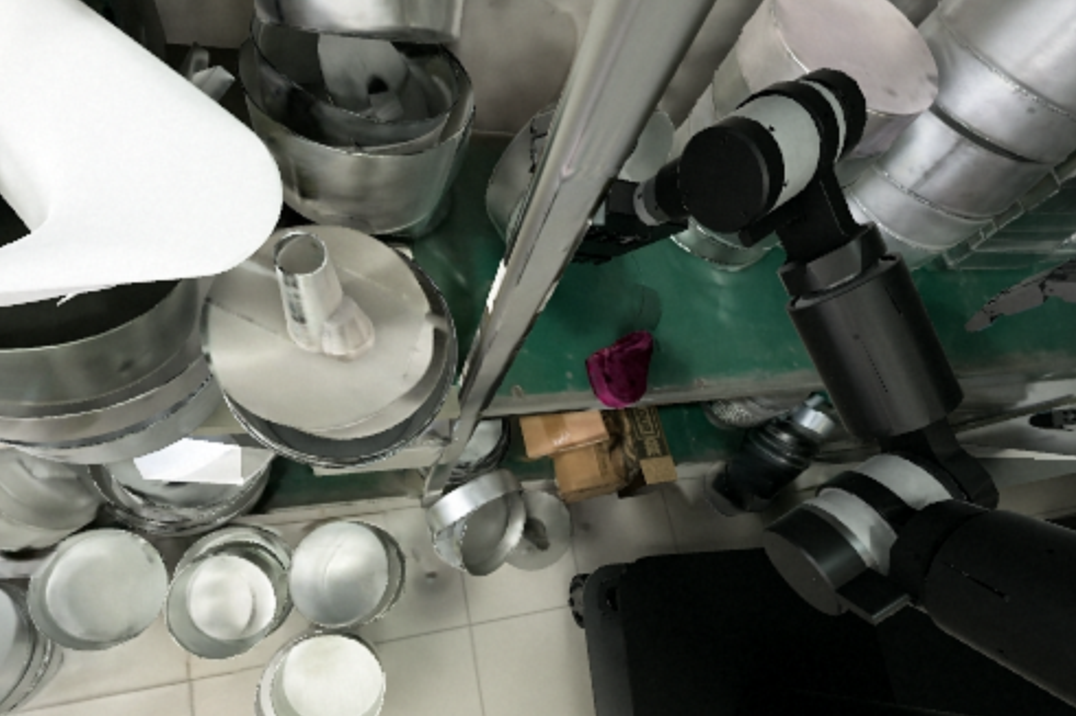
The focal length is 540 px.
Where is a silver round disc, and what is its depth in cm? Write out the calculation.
Position in the image: (292, 362)
Edges: (279, 424), (372, 237)
Size in pixels = √((372 - 279)² + (424 - 237)²) = 209 px
Real size ≈ 19.7 cm
Distance = focal length · real size / size in pixels = 540 · 19.7 / 209 = 50.9 cm
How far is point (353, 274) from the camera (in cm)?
50.5
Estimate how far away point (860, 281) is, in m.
0.358
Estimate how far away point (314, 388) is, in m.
0.472
